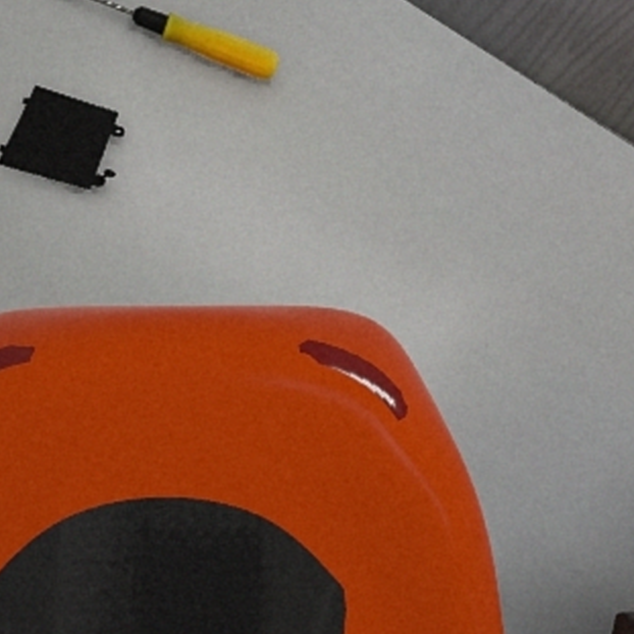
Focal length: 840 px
camera range to the black battery cover at column 80, row 127 = 42.7 centimetres
larger camera distance the surface at column 33, row 107 or the yellow screwdriver at column 217, row 51 = the yellow screwdriver at column 217, row 51
camera depth of the surface at column 351, row 557 = 9.1 centimetres
the surface at column 596, row 490 camera distance = 48.1 centimetres
